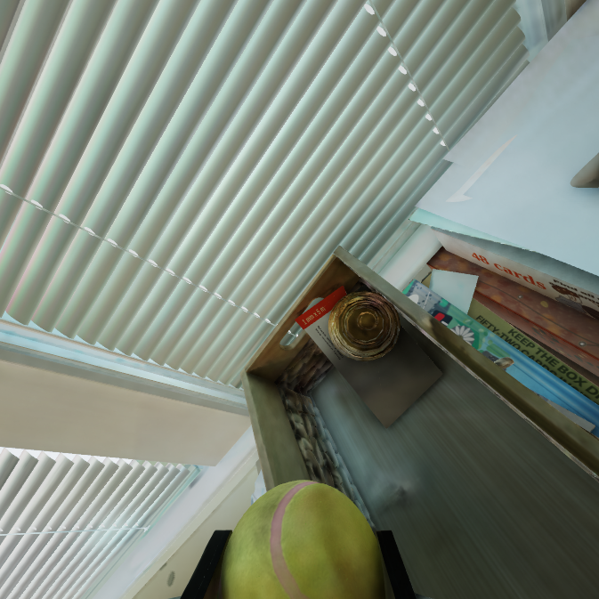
Quick one: depth of pixel (598, 278)? I need it in millimetres. Answer in JSON. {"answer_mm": 179}
Give an estimate of the distance between the yellow tennis ball located at (303, 540) and the game box located at (543, 360). I need it in millimetres. Answer in JSON. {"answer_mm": 248}
Of pixel (452, 442) and the carded pack located at (384, 359), is the latter farther from the camera? Answer in JSON. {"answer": true}
When you look at this photo, can you tell me which of the two, the game box located at (543, 360) or the yellow tennis ball located at (303, 540), is positioned farther away from the camera that took it? Answer in JSON. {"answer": "game box"}
does pixel (174, 564) exceed 2000 mm in distance from the camera
Answer in JSON. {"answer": false}
Is pixel (392, 383) more distant from the camera than 620 mm? Answer in JSON. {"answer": false}
What is the true 3D distance from the carded pack located at (384, 359) to pixel (389, 402)? I need it in millimetres. Answer in JSON. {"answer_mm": 47}
